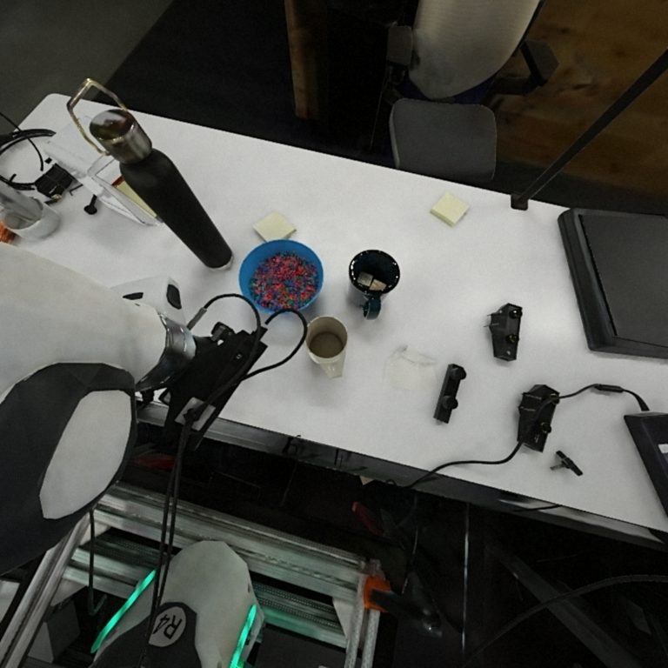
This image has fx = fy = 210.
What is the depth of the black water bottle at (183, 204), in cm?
36.4
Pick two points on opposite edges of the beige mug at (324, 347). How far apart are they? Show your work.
True size ≈ 9.3 cm
Edges: (321, 367), (331, 315)
Apparent size = √((331 − 321)² + (367 − 315)²) = 53 px
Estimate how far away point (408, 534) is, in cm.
102.6
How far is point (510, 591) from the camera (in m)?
0.983
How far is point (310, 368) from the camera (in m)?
0.453
